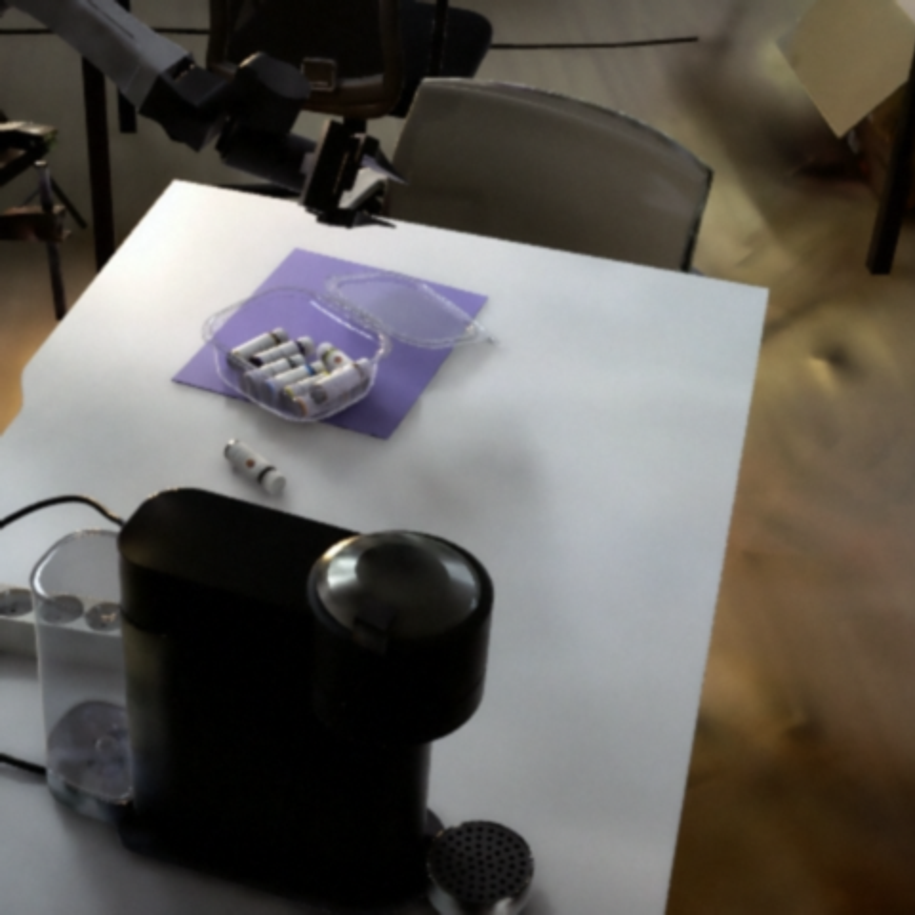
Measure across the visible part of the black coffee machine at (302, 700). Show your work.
Physical size ≈ 25.1 cm
Endpoints: (122, 649), (435, 739)
Size in the image = √((435 − 122)² + (739 − 649)²) = 326 px
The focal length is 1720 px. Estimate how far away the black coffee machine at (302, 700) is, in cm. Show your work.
Depth = focal length × physical size ÷ size in the image = 1720 × 25.1 ÷ 326 = 132.4 cm
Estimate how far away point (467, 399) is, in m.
1.957
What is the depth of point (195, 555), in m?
1.249
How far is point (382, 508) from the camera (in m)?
1.783
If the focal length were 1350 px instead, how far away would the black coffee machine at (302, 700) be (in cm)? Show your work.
Depth = focal length × physical size ÷ size in the image = 1350 × 25.1 ÷ 326 = 103.9 cm
